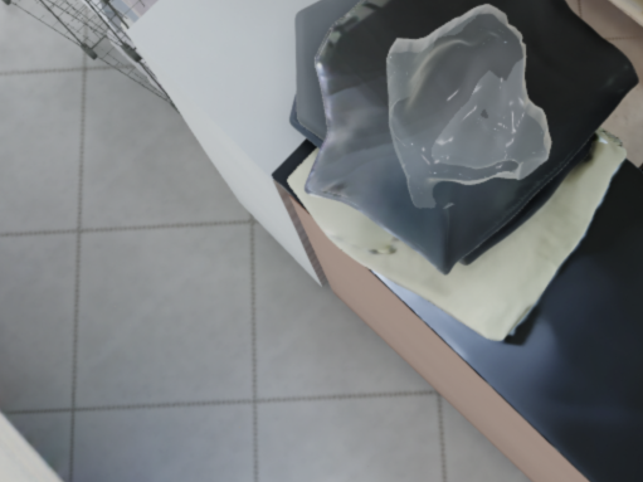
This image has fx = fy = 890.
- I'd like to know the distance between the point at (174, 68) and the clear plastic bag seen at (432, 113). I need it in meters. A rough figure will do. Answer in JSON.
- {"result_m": 0.4}
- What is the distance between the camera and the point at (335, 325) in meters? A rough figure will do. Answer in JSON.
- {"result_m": 2.1}
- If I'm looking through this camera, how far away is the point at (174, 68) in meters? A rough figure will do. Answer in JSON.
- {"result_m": 1.2}
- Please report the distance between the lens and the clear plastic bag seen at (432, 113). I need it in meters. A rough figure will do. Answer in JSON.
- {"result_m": 1.0}
